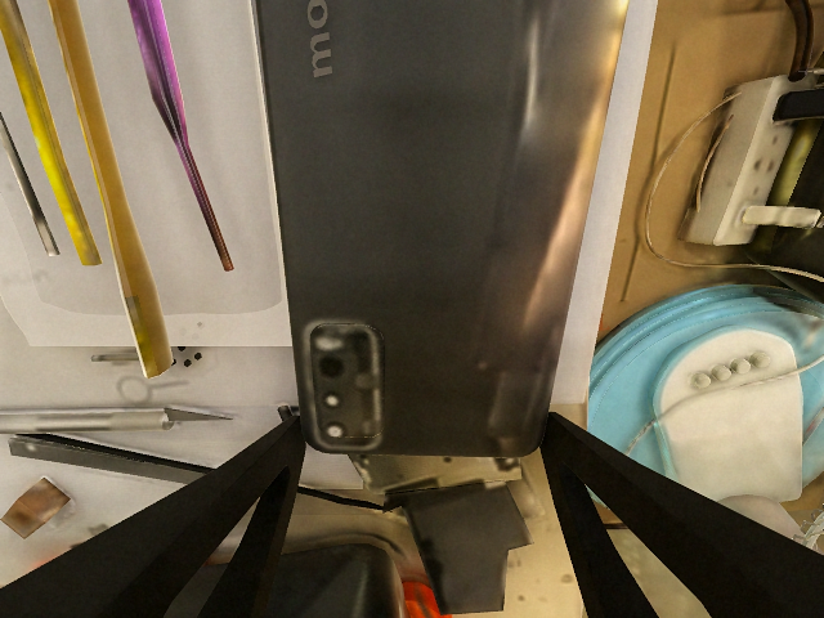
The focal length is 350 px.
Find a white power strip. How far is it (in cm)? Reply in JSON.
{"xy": [748, 142], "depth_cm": 25.8}
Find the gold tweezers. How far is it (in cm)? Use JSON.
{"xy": [133, 254], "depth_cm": 9.2}
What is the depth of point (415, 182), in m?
0.081
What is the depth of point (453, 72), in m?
0.074
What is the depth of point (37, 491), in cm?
14.0
